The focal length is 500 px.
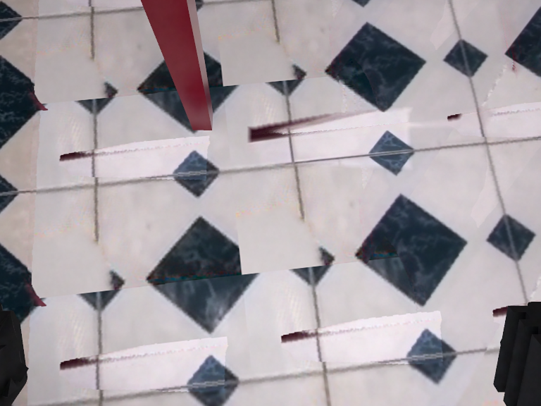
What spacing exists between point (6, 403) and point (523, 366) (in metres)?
0.08

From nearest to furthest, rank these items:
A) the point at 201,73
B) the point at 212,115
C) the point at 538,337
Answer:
the point at 538,337 → the point at 201,73 → the point at 212,115

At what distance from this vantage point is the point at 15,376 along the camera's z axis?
0.272 feet

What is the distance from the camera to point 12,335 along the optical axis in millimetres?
81

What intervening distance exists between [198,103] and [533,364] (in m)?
0.65

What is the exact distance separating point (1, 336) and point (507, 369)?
8.3 cm

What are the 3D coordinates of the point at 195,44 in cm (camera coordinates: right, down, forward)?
(-8.5, -17.8, 56.1)

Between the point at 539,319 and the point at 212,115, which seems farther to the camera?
the point at 212,115

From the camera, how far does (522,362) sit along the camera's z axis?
0.08 metres

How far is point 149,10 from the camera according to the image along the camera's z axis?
50.4cm

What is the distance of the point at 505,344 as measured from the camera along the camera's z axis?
0.08m

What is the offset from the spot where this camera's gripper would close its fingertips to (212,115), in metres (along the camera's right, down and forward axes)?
(-0.090, -0.160, 0.690)

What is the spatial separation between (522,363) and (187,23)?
20.11 inches

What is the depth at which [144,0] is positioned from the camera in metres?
0.49

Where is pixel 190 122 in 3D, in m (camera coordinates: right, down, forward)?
(-0.120, -0.122, 0.750)

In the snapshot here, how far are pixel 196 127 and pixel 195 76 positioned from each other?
0.488 ft

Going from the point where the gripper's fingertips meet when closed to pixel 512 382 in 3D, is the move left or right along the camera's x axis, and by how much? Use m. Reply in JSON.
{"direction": "right", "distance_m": 0.040}

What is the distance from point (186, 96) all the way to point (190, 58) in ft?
0.31

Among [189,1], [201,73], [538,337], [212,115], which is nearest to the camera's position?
[538,337]

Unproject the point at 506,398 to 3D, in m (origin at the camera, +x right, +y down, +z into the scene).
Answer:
(0.039, 0.033, 0.083)

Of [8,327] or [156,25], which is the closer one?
[8,327]

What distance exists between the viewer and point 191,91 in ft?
2.17

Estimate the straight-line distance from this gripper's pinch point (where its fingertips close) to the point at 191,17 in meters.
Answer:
0.50

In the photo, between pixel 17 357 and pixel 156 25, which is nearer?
pixel 17 357

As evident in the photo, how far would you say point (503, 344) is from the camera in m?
0.08

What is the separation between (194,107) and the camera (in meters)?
0.70
